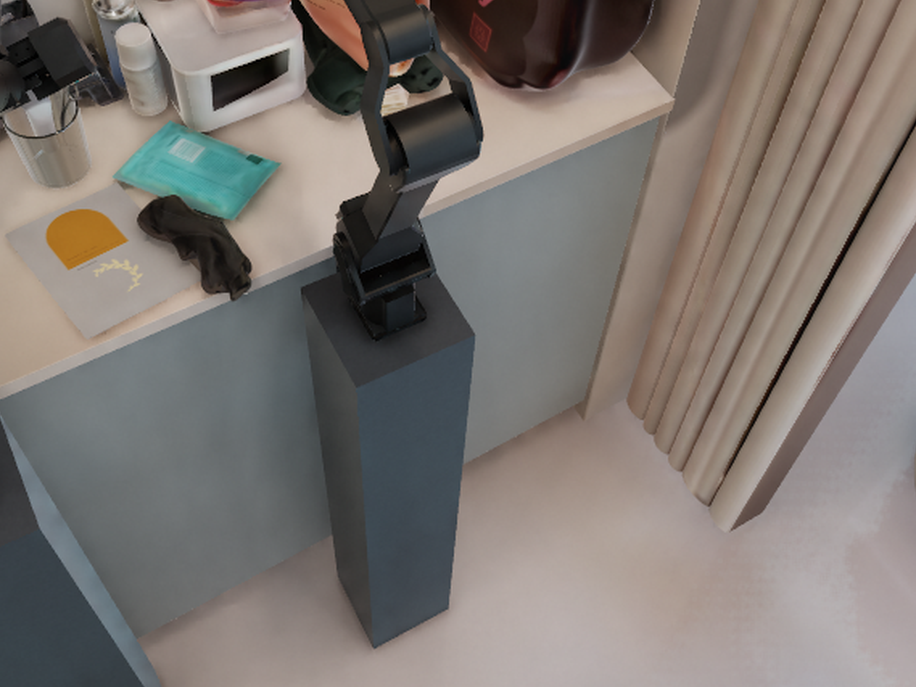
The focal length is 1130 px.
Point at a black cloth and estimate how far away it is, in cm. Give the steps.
Position in the image: (205, 246)
Edges: (184, 260), (222, 222)
Span in the image = sqrt((222 - 184)^2 + (260 - 222)^2) = 54 px
Physical span ≈ 5.8 cm
Distance = focal length * physical span / span in the image = 1130 * 5.8 / 54 = 121.4 cm
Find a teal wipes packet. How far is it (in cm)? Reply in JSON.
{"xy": [197, 164], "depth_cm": 129.1}
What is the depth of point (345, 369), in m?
1.176
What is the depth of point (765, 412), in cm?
173.2
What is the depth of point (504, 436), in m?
2.015
